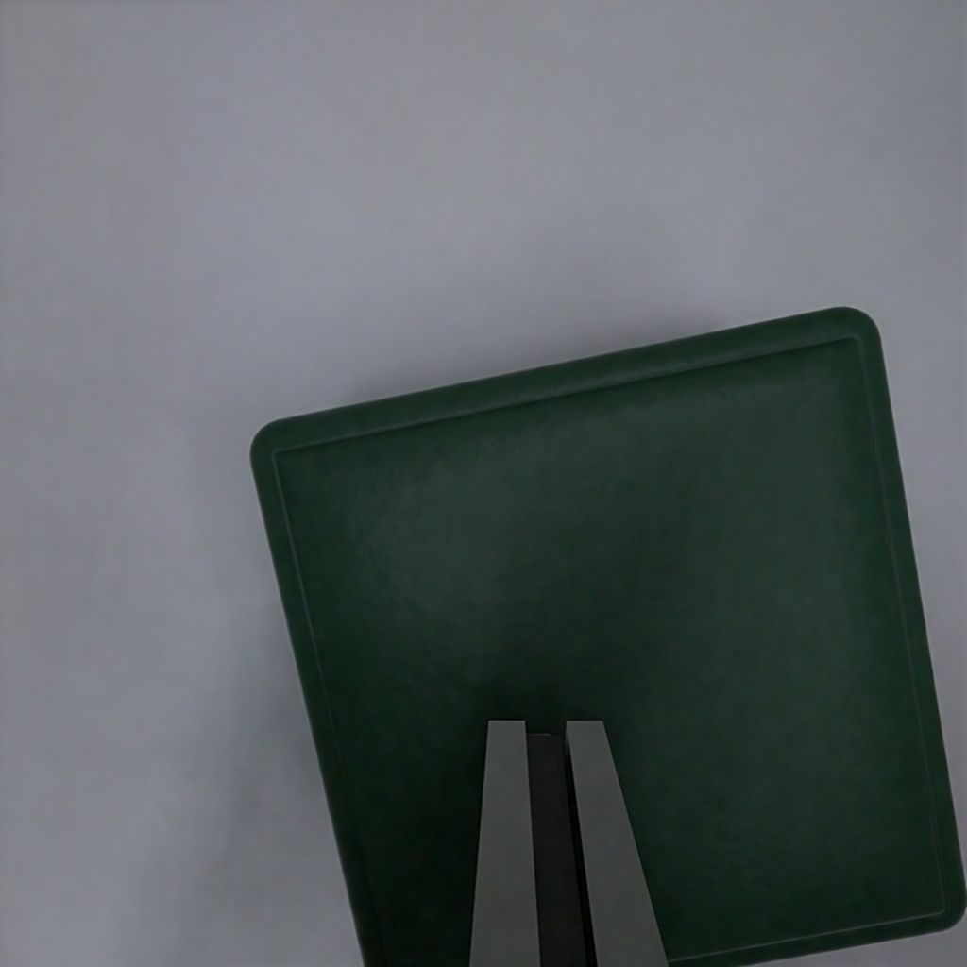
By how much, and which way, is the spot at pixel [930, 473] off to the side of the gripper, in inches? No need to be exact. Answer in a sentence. The lateral shift required before the jaws line up with the spot at pixel [930, 473] is 4 inches to the right.
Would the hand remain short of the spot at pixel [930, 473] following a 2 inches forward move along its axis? yes
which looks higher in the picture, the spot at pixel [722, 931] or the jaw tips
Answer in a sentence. In the picture, the jaw tips appear higher than the spot at pixel [722, 931].
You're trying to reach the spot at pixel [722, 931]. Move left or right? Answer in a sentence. The lateral correction needed for the spot at pixel [722, 931] is to the right.
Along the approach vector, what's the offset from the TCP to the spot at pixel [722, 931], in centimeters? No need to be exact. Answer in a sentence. The forward distance from the fingertips along the gripper's axis to the spot at pixel [722, 931] is 2 centimeters.
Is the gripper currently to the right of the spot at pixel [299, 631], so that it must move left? yes
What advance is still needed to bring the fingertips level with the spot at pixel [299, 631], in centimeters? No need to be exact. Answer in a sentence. The approach depth from the fingertips to the spot at pixel [299, 631] is about 4 centimeters.
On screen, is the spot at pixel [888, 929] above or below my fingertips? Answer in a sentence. In the photo, the spot at pixel [888, 929] is below the fingertips.
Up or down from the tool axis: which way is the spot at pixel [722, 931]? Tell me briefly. The gripper should go down.
